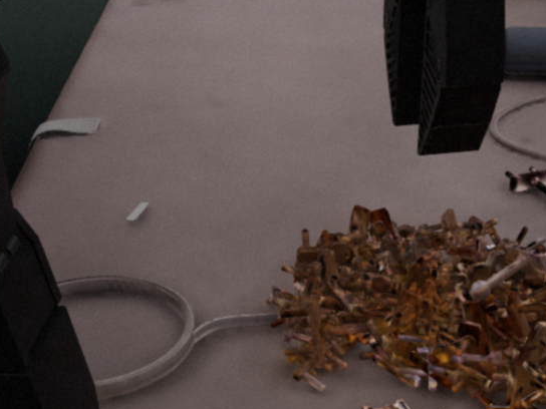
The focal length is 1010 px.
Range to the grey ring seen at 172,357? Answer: Its depth is about 38.7 centimetres.
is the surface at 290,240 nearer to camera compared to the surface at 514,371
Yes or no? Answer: no
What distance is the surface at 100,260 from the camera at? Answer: 47.5 centimetres from the camera.
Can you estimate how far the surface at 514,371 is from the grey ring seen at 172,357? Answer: About 12.8 centimetres apart.
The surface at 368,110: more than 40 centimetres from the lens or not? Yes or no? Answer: yes
